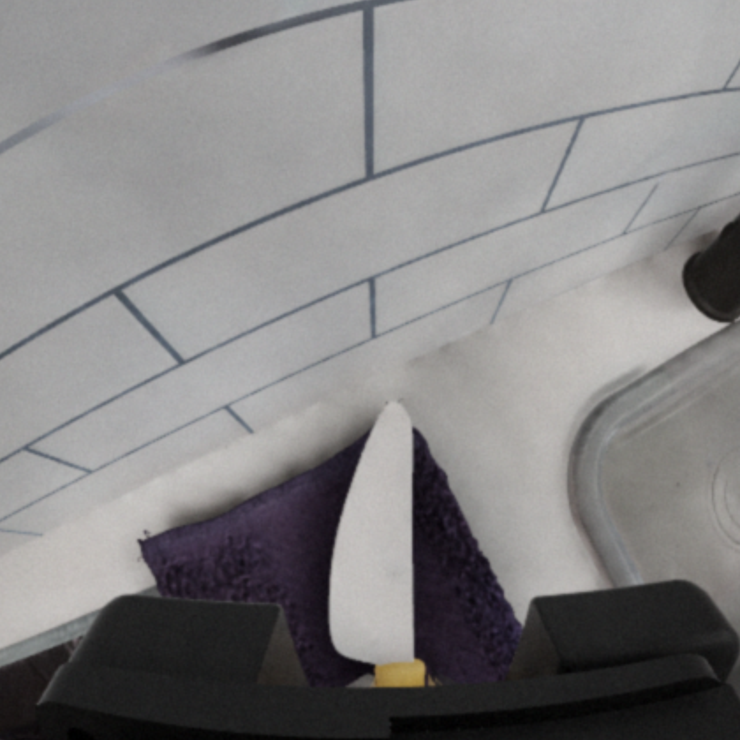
Depth-wise, which is further back, the knife at (365, 610) or point (545, 76)? The knife at (365, 610).
Depth-wise, which is further back, point (524, 552) or point (689, 268)? Point (689, 268).
Depth-wise, which is further back, point (547, 483) or point (480, 104)? Point (547, 483).
Depth-wise, which is further back, point (596, 83) or point (714, 258)? Point (714, 258).
Any idea how far point (596, 83) is from the knife at (365, 610)? Round it. Don't use digits. Fourteen centimetres.
